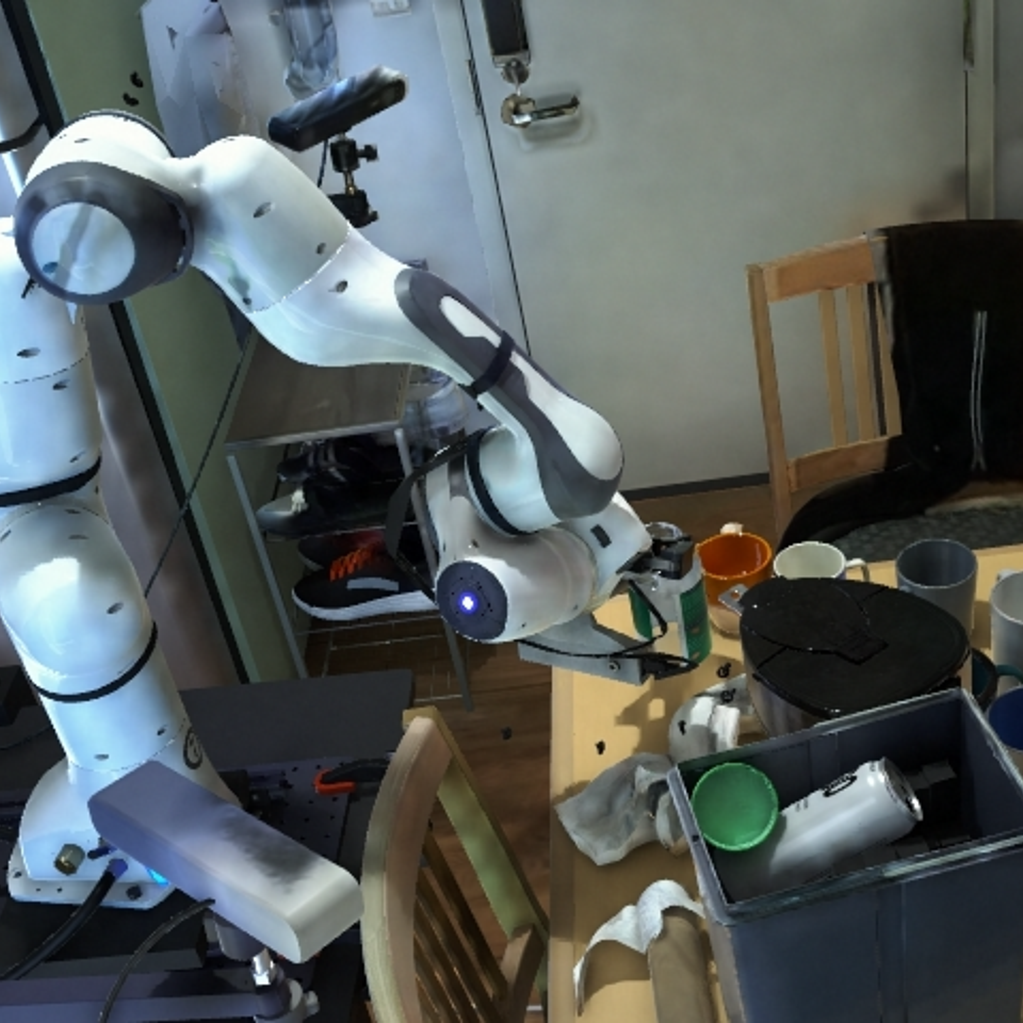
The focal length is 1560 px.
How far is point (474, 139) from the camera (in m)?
2.933
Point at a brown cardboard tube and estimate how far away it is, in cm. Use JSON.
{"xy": [668, 930], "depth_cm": 136.5}
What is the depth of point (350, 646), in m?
3.056
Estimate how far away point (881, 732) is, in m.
1.113
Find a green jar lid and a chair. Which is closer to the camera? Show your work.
Green jar lid: pixel (749, 796), depth ~ 109.1 cm
Chair: pixel (412, 793), depth ~ 149.2 cm
Compare the depths: 109.1 < 149.2
Closer to the camera: green jar lid
